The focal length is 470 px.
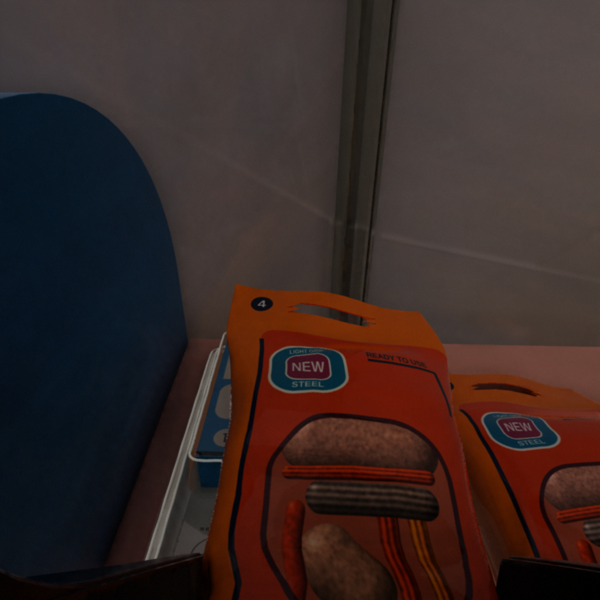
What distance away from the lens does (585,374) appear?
0.745 ft

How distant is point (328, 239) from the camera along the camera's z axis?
410 mm

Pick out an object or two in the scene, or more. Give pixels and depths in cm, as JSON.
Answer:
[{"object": "orange razor bag", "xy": [371, 486], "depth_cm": 10.6}]

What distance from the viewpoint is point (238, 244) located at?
0.286 m

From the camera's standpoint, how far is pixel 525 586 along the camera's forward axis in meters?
0.094

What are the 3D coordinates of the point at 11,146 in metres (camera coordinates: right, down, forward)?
(-0.061, -0.032, 0.100)

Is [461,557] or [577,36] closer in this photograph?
[461,557]

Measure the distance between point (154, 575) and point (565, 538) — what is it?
0.116 metres

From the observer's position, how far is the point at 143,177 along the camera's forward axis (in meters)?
0.180

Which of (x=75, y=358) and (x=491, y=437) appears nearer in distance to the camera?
(x=75, y=358)

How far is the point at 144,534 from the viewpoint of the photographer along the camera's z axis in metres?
0.158

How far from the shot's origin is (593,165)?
12.66 inches

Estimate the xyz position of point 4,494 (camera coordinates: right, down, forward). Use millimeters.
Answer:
(-62, 41, 100)

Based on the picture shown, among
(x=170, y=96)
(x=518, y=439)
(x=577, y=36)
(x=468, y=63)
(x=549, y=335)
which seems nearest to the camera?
(x=518, y=439)

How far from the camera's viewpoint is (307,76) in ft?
1.002

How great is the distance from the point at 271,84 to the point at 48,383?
0.216 meters

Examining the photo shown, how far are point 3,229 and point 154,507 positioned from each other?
0.111 m

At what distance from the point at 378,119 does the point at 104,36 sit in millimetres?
230
